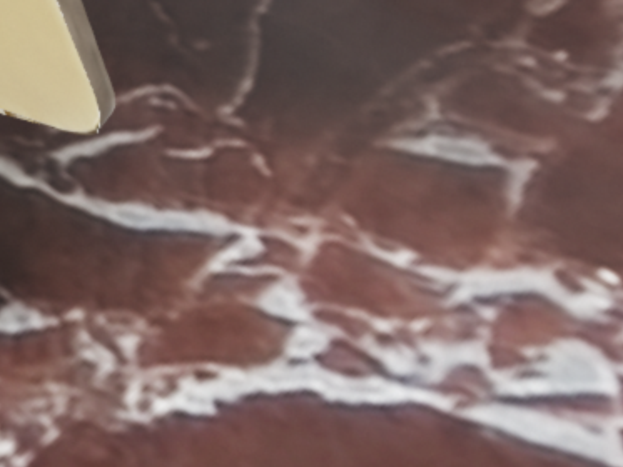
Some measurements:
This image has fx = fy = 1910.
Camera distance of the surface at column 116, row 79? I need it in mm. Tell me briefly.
226 mm from the camera.
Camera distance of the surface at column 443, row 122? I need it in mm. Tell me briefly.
218 mm from the camera.
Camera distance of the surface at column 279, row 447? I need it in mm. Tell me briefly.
197 mm from the camera.
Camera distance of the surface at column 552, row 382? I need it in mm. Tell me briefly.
198 mm from the camera.
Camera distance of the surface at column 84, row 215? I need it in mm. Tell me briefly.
215 mm from the camera.
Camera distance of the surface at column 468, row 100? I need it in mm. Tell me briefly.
219 mm from the camera.
